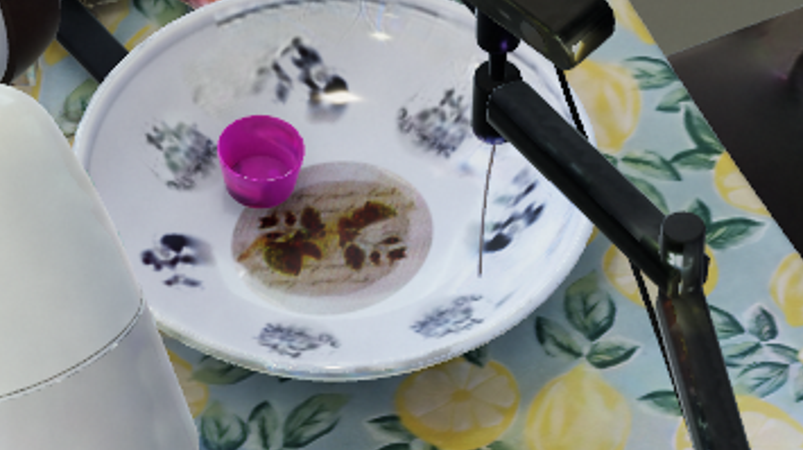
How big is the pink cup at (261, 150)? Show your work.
Actual span ~ 6.2 cm
Opposite edges: (261, 115), (261, 208)
Span in the image = 208 - 115 = 93 px
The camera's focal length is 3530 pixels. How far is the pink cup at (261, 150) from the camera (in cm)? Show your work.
Distance from the camera = focal length * actual span / span in the image = 3530 * 6.2 / 93 = 235.3 cm
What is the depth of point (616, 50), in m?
2.42
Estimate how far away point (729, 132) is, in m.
2.75
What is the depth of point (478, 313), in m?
2.23
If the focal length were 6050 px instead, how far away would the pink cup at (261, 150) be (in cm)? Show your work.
Distance from the camera = focal length * actual span / span in the image = 6050 * 6.2 / 93 = 403.3 cm
